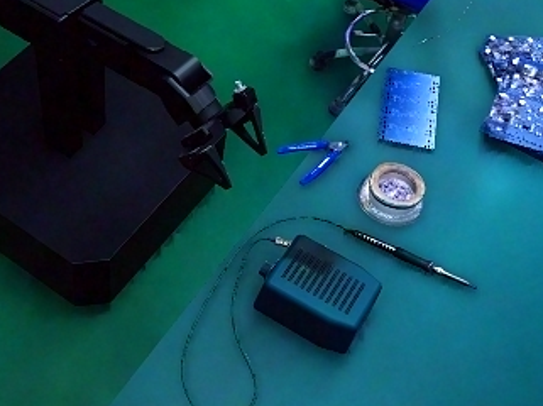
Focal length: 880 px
Before I do anything, I need to know how wide the blue circuit board at [413, 110] is. I need it in cm. Say it as you would aloud.
Answer: ten centimetres
To pick up the teal box at [313, 276], how wide is it across? I need it in cm. Say it as you would aloud.
Answer: eighteen centimetres
Which is the more faraway one, the teal box at [313, 276] or the stool at [351, 7]?
Answer: the stool
Could you work out the distance between the blue circuit board at [413, 110] and the stool at [351, 7]? I need it in cm. Say it as you would aloud.
Answer: one hundred twenty-seven centimetres
